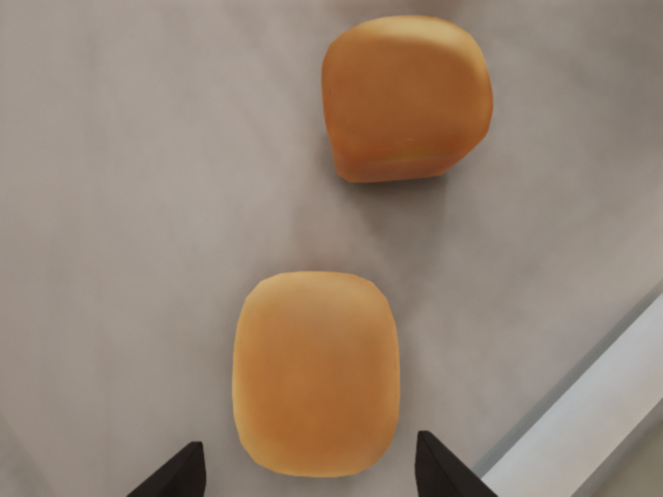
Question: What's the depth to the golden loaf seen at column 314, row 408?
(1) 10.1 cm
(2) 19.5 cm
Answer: (1) 10.1 cm

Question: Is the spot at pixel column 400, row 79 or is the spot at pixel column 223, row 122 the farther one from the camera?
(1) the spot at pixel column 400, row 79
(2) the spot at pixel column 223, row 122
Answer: (2) the spot at pixel column 223, row 122

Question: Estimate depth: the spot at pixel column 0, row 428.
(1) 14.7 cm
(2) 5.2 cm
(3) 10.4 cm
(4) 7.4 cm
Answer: (1) 14.7 cm

